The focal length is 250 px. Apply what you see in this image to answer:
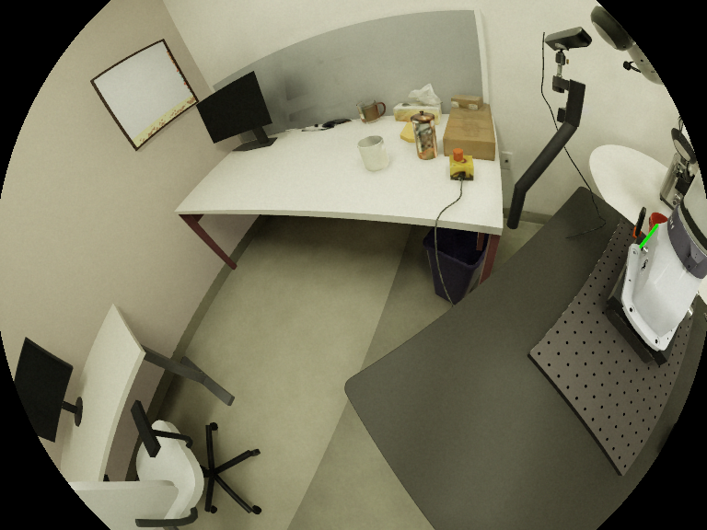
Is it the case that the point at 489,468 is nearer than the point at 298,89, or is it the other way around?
the point at 489,468

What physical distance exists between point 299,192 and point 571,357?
3.229 feet

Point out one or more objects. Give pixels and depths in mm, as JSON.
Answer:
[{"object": "white cup", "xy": [373, 161], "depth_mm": 844}, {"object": "mug", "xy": [369, 113], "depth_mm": 1146}, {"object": "emergency stop button", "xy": [458, 168], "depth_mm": 696}, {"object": "jar", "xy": [420, 130], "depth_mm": 751}, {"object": "large cardboard box", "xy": [467, 138], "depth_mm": 739}, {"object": "small carton", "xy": [465, 101], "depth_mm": 872}]

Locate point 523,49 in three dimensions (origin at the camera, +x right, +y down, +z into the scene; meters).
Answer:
(0.761, -0.967, 0.613)

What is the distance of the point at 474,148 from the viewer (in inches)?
29.37

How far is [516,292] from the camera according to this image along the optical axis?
364 mm

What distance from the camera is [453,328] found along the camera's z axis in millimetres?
369

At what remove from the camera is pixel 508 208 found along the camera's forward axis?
140.2 centimetres

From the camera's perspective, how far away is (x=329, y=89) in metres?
1.170

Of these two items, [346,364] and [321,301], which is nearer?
[346,364]

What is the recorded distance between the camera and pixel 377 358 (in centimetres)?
121.4

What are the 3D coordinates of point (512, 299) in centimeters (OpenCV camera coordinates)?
(27.1, 5.9, 36.0)

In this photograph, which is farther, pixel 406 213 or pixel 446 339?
pixel 406 213

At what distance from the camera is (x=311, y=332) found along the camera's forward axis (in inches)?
55.67

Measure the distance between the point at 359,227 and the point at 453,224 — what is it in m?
1.200

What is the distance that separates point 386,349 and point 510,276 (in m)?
0.950

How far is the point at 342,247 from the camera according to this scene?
5.732 ft

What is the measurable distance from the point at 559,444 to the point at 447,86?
1357 millimetres
